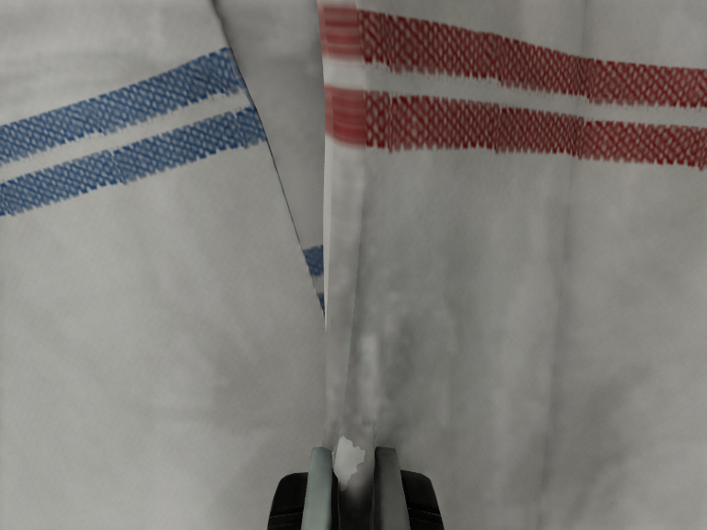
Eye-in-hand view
**Question:** is the surface at column 204, row 5 closer than 20 centimeters to the camera
Reply YES or NO.
**Answer:** YES.

**Question:** What distance separates the surface at column 21, row 491 from the camera? (Unit: cm) Roughly is fine. Tell me briefly.
**Answer:** 19 centimeters from the camera.

**Question:** distance between the surface at column 311, row 422 and the surface at column 204, row 5? (Unit: cm) Roughly is fine. Tell me briefly.
**Answer:** Looks like 12 centimeters.

**Question:** Between the surface at column 645, row 180 and the surface at column 21, row 491, what's the distance? (Unit: cm) Roughly is fine. Tell me briefly.
**Answer:** Around 22 centimeters, point to point.

**Question:** Relative to the surface at column 645, row 180, how far back does the surface at column 311, row 422 sit? (Unit: cm) Roughly is fine. Tell me briefly.
**Answer:** Close to 3 centimeters.

